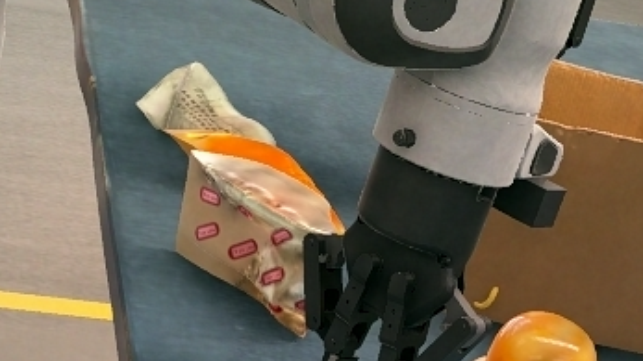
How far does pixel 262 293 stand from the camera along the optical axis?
4.575 feet

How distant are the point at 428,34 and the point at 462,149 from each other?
0.090 meters

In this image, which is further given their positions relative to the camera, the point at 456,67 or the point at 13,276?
the point at 13,276

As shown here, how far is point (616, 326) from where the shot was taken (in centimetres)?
144.0

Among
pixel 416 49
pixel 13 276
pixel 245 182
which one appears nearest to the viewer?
pixel 416 49

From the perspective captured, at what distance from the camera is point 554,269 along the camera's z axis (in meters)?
1.426

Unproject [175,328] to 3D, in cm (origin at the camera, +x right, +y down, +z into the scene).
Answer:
(-9.4, 9.5, 133.7)

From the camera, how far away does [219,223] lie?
4.563ft

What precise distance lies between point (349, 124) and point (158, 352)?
0.488 meters

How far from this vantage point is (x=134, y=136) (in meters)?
1.621

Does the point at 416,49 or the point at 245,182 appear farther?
the point at 245,182

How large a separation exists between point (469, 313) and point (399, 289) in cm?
4.4

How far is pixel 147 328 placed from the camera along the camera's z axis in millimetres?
1328

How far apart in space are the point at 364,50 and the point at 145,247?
37.0 centimetres

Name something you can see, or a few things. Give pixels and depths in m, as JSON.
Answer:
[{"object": "beige packet", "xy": [254, 211], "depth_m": 1.361}]

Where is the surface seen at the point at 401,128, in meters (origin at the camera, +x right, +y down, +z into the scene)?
(0.046, -0.030, 1.189)

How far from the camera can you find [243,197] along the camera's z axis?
1.367 meters

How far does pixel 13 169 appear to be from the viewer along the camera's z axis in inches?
132.90
